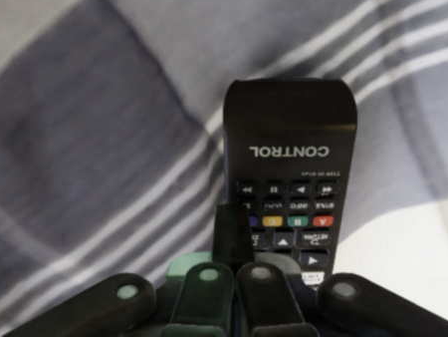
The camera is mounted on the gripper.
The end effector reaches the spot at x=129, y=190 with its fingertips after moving 3.7 cm to the left, 1.0 cm up and 0.9 cm forward.
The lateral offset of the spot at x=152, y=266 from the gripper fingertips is 3.2 cm to the left.
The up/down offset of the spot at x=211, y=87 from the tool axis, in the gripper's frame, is 4.7 cm up.
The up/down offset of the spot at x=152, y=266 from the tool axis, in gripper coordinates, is 2.7 cm down.
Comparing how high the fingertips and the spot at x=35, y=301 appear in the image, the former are higher.
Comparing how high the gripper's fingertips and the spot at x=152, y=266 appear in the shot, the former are higher.
